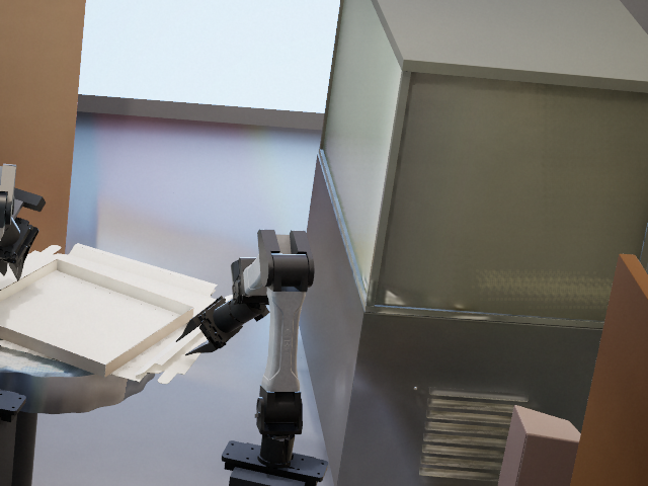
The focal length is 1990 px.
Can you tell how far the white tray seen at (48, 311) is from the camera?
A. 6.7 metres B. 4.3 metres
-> B.
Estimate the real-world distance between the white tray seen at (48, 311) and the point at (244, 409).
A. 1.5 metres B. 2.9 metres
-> A.
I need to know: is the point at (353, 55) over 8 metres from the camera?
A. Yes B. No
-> B.
